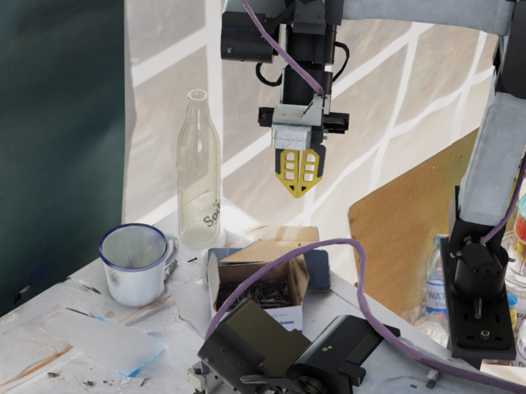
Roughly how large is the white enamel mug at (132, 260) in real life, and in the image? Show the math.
Real size ≈ 10.7 cm
Edge pixels: (116, 300), (148, 224)
Size in the image = √((148 − 116)² + (300 − 224)²) = 82 px
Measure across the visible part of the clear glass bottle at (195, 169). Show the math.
Real size ≈ 5.8 cm
Edge pixels: (176, 169), (220, 169)
Size in the image = 220 − 176 = 44 px
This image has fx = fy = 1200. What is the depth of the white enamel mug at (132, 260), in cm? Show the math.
Distance = focal length × real size ÷ size in the image = 1200 × 10.7 ÷ 82 = 156.6 cm
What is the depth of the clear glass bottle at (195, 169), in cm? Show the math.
Distance = focal length × real size ÷ size in the image = 1200 × 5.8 ÷ 44 = 158.2 cm
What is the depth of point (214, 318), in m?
1.078
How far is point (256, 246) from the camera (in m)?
1.616
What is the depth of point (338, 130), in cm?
136.1
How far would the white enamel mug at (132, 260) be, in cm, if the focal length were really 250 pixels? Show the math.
Distance = focal length × real size ÷ size in the image = 250 × 10.7 ÷ 82 = 32.6 cm
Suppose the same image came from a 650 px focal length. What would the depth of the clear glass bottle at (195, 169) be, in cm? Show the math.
Distance = focal length × real size ÷ size in the image = 650 × 5.8 ÷ 44 = 85.7 cm
